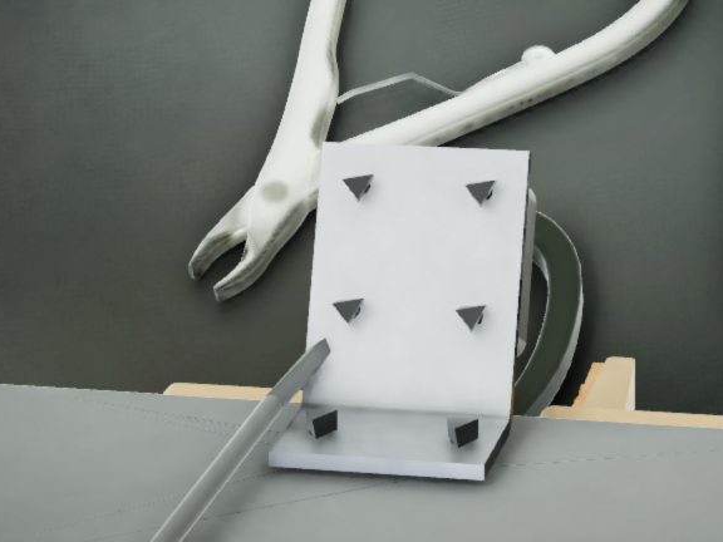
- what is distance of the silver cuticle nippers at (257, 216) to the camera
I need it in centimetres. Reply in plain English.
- The camera is separated from the silver cuticle nippers at (257, 216) by 58 cm.
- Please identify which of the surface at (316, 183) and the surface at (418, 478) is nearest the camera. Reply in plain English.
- Out of the surface at (316, 183) and the surface at (418, 478), closest to the camera is the surface at (418, 478).
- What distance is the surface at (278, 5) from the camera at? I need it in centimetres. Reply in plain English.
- The depth at the surface at (278, 5) is 62 cm.
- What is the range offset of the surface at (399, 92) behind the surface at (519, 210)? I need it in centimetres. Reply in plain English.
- The offset in depth of the surface at (399, 92) relative to the surface at (519, 210) is 18 cm.
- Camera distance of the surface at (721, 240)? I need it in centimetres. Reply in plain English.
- The camera sees the surface at (721, 240) at a depth of 58 cm.
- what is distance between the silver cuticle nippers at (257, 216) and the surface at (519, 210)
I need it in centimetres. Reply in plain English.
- In the real scene, the silver cuticle nippers at (257, 216) and the surface at (519, 210) are separated by 16 cm, point to point.
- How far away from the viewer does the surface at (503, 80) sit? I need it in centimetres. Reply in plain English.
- From the viewpoint of this photo, the surface at (503, 80) is 60 cm away.
